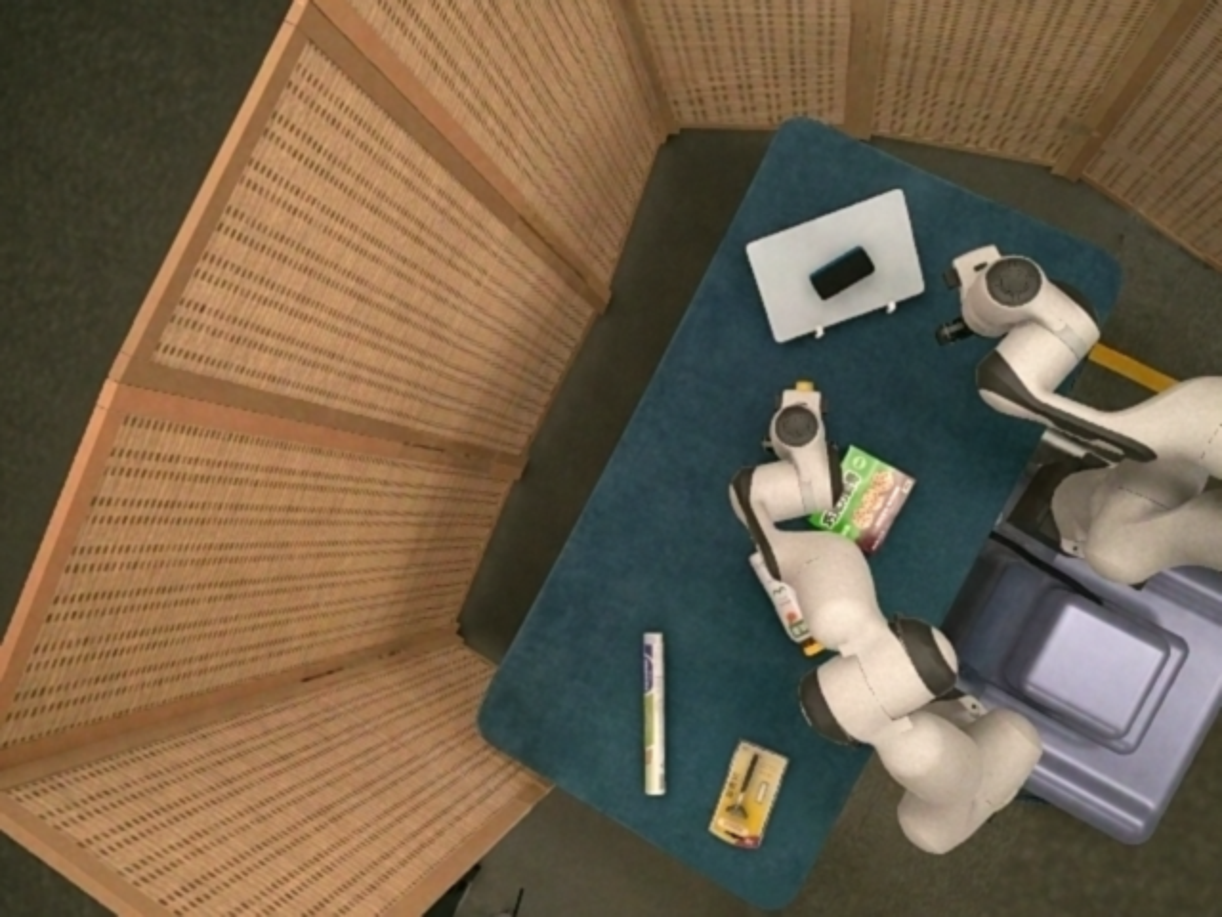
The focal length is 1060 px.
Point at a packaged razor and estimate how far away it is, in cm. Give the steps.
Location: (747, 795)
Endpoints: (732, 844), (764, 748)
Size in the image = √((764 − 732)² + (844 − 748)²) = 101 px
Actual size ≈ 19.2 cm
Depth = focal length × actual size / size in the image = 1060 × 19.2 / 101 = 201.5 cm
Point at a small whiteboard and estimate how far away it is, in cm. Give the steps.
Location: (894, 266)
Endpoints: (758, 293), (914, 238)
Size in the image = √((914 − 758)² + (293 − 238)²) = 165 px
Actual size ≈ 29.7 cm
Depth = focal length × actual size / size in the image = 1060 × 29.7 / 165 = 190.8 cm
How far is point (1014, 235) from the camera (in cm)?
201.3
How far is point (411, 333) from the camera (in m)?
1.89
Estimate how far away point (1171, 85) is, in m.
2.04
